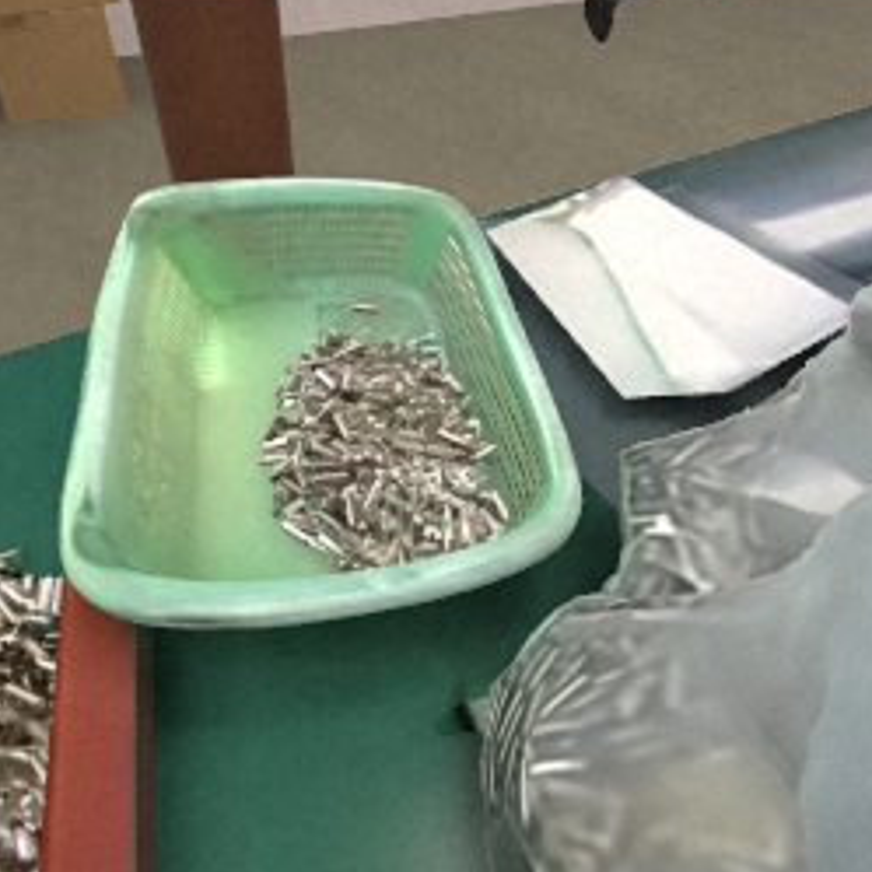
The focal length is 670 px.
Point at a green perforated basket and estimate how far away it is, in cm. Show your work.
Location: (141, 492)
Endpoints: (81, 402), (552, 402)
Size in pixels = 552 - 81 = 471 px
True size ≈ 21.9 cm
Distance = focal length * true size / size in pixels = 670 * 21.9 / 471 = 31.2 cm
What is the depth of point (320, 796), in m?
0.262
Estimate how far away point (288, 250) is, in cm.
46.3
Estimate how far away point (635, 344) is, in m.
0.439
